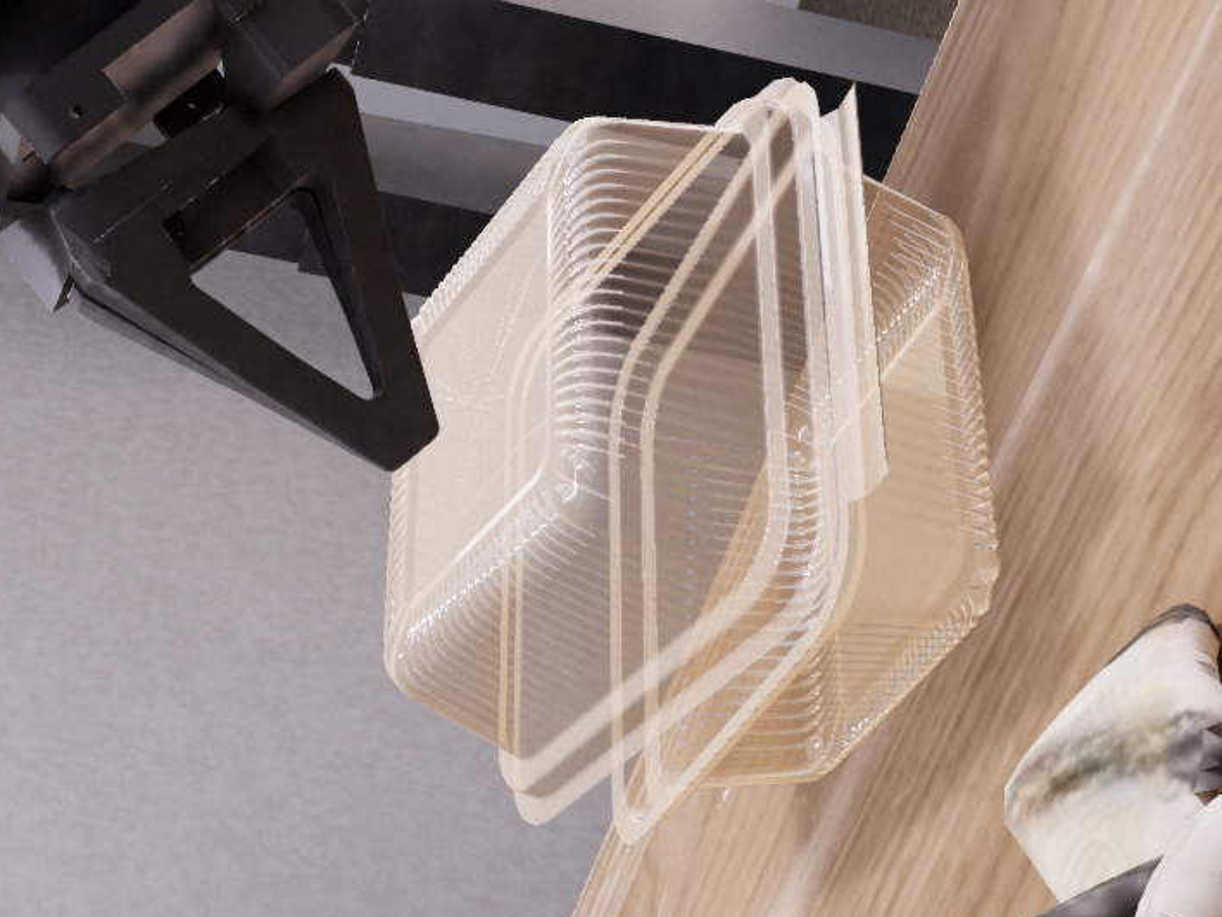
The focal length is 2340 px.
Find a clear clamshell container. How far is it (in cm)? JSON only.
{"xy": [680, 482], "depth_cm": 42.9}
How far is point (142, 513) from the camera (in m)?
2.379
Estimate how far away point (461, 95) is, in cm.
98.1
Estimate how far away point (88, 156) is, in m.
0.522
